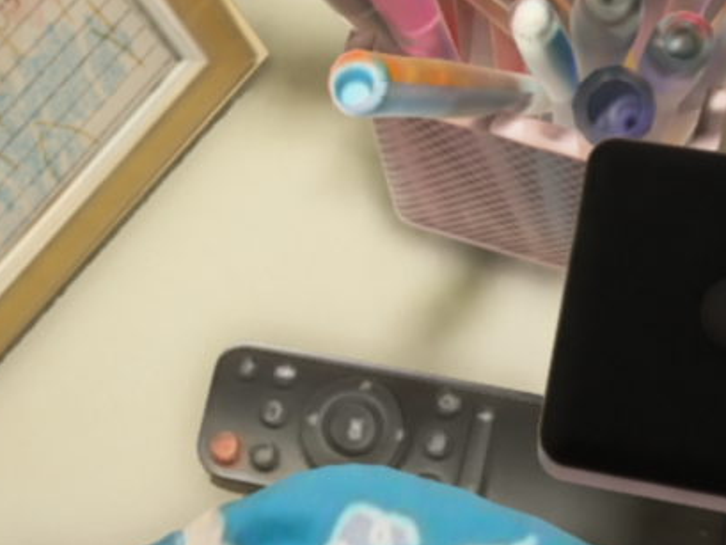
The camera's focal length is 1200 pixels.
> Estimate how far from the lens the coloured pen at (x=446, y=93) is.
About 21.3 cm
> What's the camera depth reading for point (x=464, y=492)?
About 29.7 cm
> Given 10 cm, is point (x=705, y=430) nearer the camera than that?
No
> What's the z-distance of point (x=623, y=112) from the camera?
About 20.3 cm
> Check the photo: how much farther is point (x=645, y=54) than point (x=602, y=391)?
About 8.2 cm
